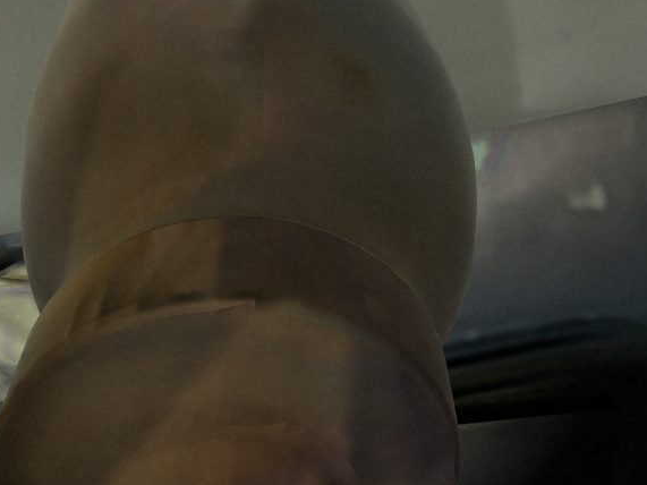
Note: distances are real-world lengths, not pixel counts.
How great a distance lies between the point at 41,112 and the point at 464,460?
0.733ft

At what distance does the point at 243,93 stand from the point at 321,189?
0.047ft

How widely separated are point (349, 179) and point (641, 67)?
0.696 ft

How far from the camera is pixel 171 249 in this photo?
108 millimetres

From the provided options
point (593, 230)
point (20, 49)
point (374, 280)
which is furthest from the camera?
point (593, 230)

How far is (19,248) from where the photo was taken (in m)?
0.34

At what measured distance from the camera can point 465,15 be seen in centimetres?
30.9

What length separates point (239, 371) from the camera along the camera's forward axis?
0.10m

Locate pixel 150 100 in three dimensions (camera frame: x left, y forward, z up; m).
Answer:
(0.019, 0.130, 0.016)

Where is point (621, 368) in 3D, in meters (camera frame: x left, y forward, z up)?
(-0.092, 0.375, -0.039)

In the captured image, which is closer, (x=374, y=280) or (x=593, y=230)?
(x=374, y=280)

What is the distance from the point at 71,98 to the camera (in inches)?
5.37

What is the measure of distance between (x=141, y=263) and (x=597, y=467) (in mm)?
251

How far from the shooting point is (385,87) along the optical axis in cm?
13.8

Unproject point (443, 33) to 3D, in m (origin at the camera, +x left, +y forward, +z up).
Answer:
(-0.031, 0.311, 0.055)

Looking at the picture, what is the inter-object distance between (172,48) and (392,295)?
0.136 ft

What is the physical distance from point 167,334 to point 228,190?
24mm

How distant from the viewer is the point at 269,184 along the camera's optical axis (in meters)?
0.12

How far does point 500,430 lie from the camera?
1.143 feet

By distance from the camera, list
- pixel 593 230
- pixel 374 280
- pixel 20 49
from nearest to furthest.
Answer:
pixel 374 280 < pixel 20 49 < pixel 593 230

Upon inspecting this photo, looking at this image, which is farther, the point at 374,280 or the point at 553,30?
the point at 553,30

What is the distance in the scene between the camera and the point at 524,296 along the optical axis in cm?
36.0
